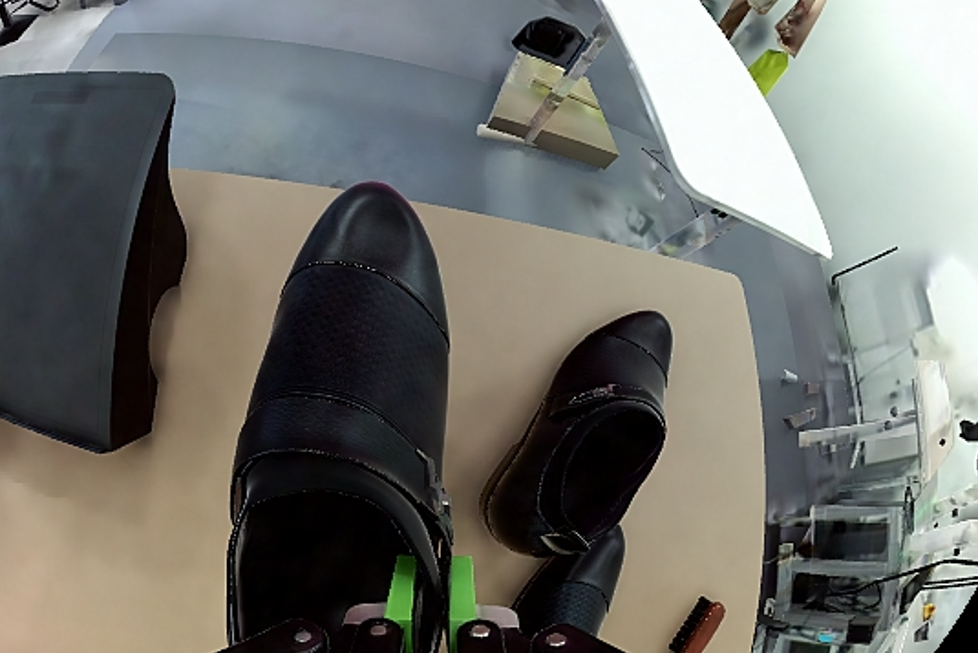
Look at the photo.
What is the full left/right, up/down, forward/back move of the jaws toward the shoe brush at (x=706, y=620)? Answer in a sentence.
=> 277mm right, 237mm down and 178mm forward to get there.
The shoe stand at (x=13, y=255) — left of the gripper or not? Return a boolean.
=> True
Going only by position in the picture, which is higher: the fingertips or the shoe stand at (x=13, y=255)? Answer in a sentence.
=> The shoe stand at (x=13, y=255) is higher in the picture.
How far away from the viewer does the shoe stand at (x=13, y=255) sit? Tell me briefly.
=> Looks like 174mm.
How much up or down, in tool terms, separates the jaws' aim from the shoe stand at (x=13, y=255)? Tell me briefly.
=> Target offset 127mm up.
